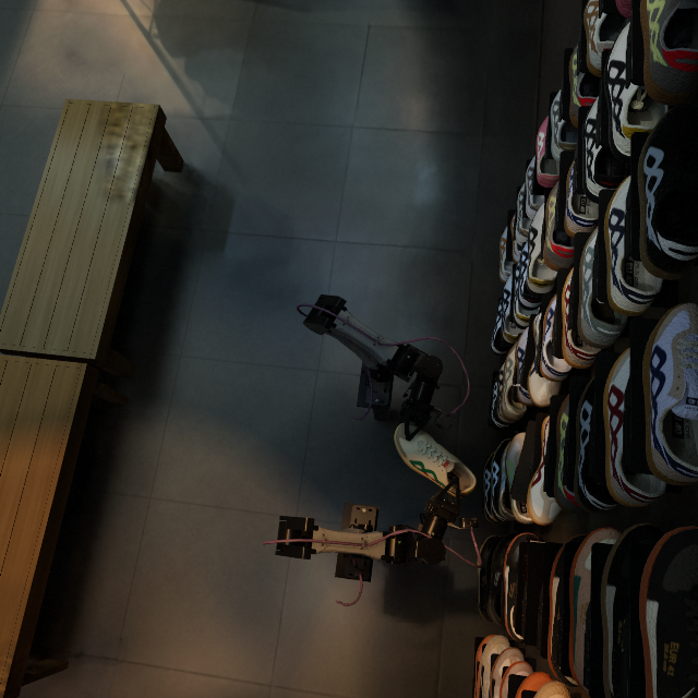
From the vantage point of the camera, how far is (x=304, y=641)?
2334 millimetres

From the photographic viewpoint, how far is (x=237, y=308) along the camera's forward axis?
9.017 ft

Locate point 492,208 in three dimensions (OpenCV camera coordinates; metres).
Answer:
(0.639, -0.625, 2.792)

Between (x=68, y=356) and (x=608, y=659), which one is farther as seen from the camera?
(x=68, y=356)

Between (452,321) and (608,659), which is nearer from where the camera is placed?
(608,659)

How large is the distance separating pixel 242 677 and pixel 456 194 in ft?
7.102

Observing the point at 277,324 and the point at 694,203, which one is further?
the point at 277,324

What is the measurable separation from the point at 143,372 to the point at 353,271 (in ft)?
3.317

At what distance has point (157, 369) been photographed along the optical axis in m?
2.694

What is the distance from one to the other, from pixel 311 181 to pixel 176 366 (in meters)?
1.047

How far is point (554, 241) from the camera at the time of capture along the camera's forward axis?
5.256ft

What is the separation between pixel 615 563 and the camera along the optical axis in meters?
0.907

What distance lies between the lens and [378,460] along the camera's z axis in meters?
2.507

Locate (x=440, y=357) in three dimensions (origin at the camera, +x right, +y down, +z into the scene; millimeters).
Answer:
(380, 34, 2612)

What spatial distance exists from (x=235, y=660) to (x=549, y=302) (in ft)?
5.750

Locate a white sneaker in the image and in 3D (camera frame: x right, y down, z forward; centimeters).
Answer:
(433, 461), at (20.9, 27.9, 154.9)

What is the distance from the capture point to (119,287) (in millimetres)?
2448

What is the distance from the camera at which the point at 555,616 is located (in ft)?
3.864
